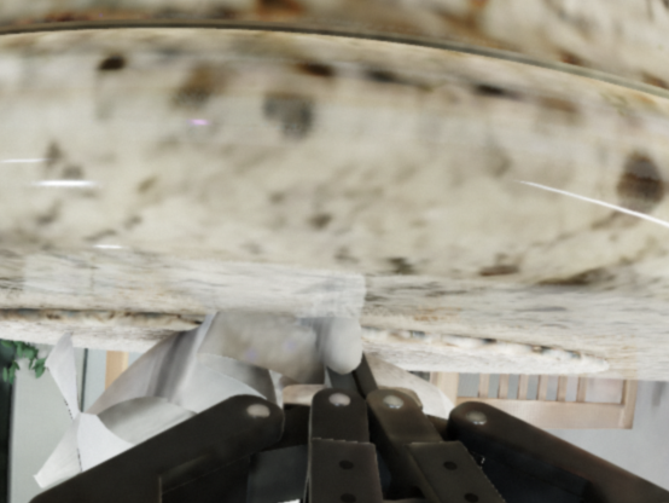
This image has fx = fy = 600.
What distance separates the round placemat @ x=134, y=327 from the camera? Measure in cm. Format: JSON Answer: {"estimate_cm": 16.4}
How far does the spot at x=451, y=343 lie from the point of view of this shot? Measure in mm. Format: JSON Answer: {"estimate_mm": 175}
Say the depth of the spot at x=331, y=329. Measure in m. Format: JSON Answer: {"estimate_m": 0.147}
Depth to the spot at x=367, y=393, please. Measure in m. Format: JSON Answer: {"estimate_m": 0.136}
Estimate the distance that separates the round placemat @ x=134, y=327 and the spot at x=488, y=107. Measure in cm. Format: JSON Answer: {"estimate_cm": 12.5}
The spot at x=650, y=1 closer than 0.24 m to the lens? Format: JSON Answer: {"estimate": true}
